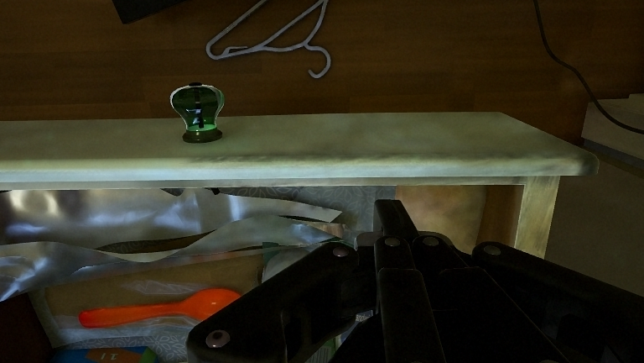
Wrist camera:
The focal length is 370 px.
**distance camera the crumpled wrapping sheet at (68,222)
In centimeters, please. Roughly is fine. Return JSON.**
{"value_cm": 31}

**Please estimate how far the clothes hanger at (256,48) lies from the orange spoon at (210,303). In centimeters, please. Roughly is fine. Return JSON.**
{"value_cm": 73}

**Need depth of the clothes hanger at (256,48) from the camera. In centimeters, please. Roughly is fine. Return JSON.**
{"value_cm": 92}

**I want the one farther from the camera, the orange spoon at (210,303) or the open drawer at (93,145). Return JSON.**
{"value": "orange spoon"}

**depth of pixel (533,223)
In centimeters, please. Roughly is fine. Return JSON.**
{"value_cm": 22}

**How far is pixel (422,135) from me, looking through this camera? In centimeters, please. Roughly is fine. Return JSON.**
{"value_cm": 24}

